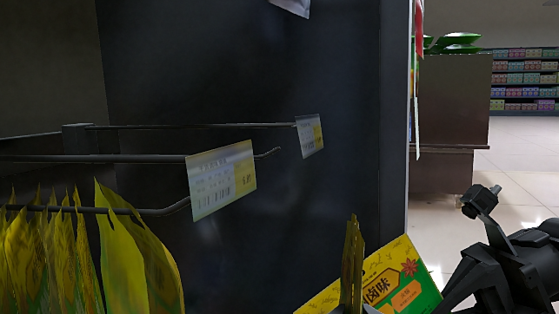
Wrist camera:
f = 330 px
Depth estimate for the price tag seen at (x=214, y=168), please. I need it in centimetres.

Around 19.5 cm.

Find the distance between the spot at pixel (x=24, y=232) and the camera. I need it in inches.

Around 10.1 in.

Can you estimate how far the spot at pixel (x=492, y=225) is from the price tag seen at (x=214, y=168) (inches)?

Around 11.4 in.

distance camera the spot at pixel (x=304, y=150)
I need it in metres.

Around 0.333 m.

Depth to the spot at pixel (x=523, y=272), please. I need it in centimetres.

Around 25.7 cm.

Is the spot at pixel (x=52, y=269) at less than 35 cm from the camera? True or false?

True.

